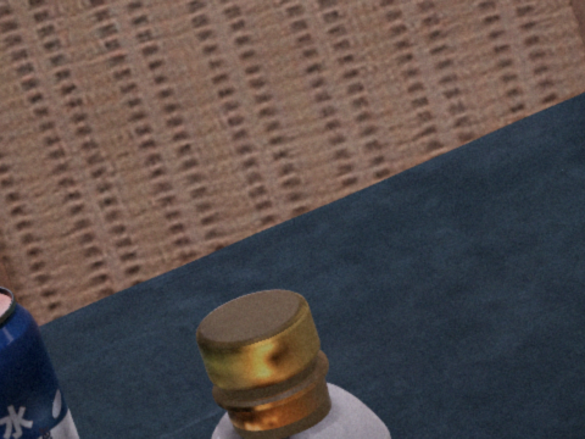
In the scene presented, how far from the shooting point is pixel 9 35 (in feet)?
6.487

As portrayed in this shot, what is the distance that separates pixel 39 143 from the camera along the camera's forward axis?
2.008 m

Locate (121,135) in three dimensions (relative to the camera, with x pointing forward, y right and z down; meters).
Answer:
(2.007, -0.119, -0.058)

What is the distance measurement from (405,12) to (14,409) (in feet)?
2.480

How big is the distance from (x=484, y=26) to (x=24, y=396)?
768 mm

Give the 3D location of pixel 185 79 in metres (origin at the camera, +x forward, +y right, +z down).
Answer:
(1.991, -0.073, -0.096)

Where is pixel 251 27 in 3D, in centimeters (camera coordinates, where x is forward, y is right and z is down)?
(197.6, -2.8, -13.1)

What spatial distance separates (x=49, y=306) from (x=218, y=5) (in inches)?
10.08

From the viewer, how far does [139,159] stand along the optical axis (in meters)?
2.014

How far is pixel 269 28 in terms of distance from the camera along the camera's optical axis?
1.977 m

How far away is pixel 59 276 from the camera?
80.62 inches

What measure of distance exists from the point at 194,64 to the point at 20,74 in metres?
0.120

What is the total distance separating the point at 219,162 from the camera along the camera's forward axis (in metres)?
2.015

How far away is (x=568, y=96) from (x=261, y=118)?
0.212m

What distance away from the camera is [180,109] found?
6.559 feet

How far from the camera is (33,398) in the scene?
1285 millimetres

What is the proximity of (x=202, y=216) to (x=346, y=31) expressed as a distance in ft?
0.556

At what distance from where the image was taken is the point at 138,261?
2044mm
